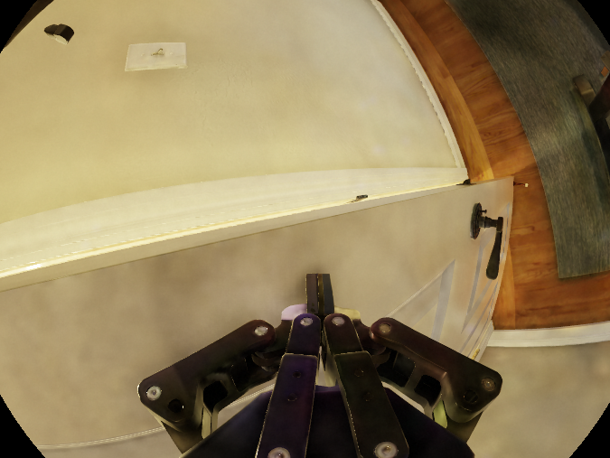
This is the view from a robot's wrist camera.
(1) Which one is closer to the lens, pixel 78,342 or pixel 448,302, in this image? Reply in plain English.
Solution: Pixel 78,342 is nearer the lens.
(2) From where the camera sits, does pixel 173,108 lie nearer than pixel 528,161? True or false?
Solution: True
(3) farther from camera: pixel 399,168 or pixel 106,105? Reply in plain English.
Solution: Pixel 399,168.
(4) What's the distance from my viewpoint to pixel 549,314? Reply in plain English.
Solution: I'd estimate 74.2 cm.
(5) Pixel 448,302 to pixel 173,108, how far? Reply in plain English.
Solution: ~56.2 cm
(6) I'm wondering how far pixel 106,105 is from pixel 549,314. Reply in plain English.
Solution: roughly 180.5 cm
